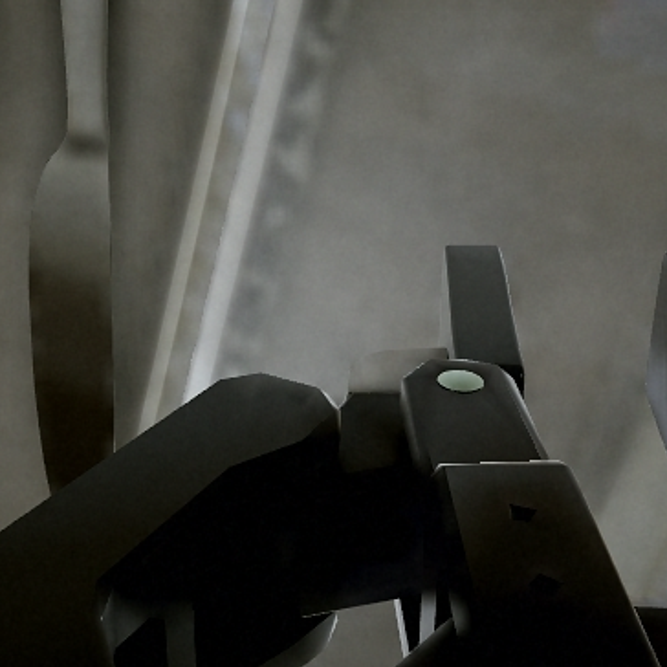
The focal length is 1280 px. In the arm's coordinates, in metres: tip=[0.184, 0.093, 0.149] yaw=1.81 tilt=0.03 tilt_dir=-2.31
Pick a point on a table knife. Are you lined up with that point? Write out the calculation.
Table knife: at (63, 213)
Going straight down, the gripper lands at: (504, 91)
Offset right in the image ≈ -0.101 m
Offset up in the image ≈ -0.031 m
Image right, in the arm's axes = (cos(yaw), sin(yaw)) = (cos(1.81), sin(1.81)) = (-0.237, 0.972)
Image up, in the arm's axes = (-sin(yaw), cos(yaw)) = (-0.972, -0.237)
Move = offset right × image right + offset up × image up = -0.101 × (-0.237, 0.972) + (-0.031) × (-0.972, -0.237) = (0.054, -0.091) m
Target = tip + move = (0.184, 0.093) + (0.054, -0.091) = (0.238, 0.002) m
Distance to move = √(0.054² + (-0.091)²) = 0.106 m
Lined up (within 0.02 m)? 0.106 ≥ 0.02, so no
